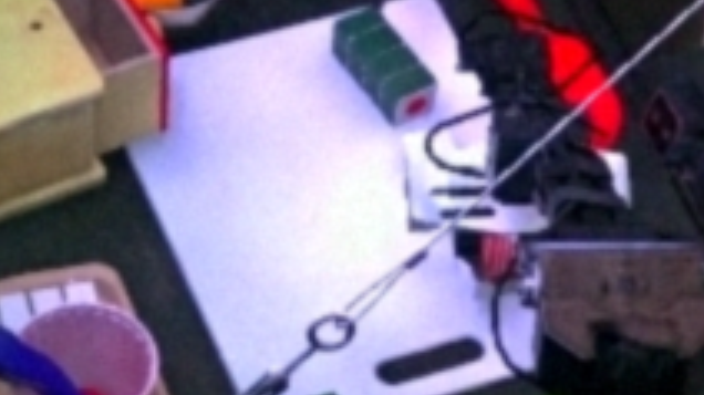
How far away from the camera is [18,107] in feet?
6.67

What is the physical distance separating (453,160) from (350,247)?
0.625ft

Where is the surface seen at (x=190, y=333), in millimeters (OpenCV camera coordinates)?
(-115, 97, 2058)

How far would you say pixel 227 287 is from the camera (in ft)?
6.81

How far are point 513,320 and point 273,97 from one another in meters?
0.27

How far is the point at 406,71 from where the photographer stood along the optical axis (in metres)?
2.16

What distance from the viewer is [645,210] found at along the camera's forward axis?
2152mm

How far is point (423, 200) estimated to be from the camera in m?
1.93

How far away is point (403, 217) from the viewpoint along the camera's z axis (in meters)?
2.12

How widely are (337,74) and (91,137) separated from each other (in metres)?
0.21

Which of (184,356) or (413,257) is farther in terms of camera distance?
(184,356)

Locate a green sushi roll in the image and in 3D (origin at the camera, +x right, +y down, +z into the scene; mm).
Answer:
(363,51), at (9, -110, 2174)

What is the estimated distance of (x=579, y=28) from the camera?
2.26 metres

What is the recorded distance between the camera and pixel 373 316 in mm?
2066

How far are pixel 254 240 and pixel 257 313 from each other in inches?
2.61

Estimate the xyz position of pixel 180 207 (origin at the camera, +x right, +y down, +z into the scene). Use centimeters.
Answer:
(-12.5, 0.7, 211.9)
